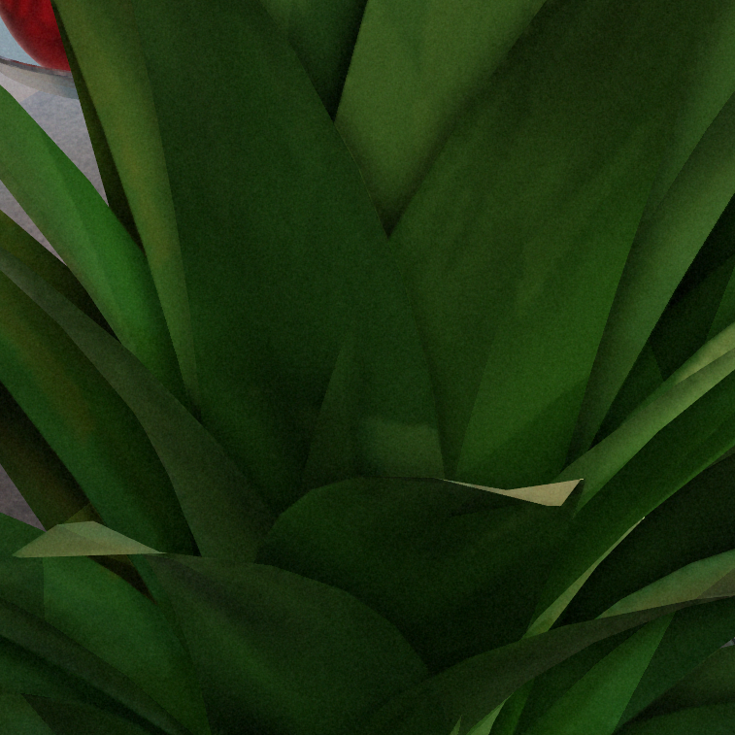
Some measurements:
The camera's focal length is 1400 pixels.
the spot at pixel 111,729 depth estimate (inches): 3.4
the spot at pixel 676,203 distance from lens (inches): 3.1
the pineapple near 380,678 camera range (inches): 3.0
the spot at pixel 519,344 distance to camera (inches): 2.9
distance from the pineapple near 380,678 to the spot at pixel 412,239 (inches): 1.0
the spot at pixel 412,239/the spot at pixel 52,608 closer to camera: spot at pixel 412,239
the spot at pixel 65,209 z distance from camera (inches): 3.2
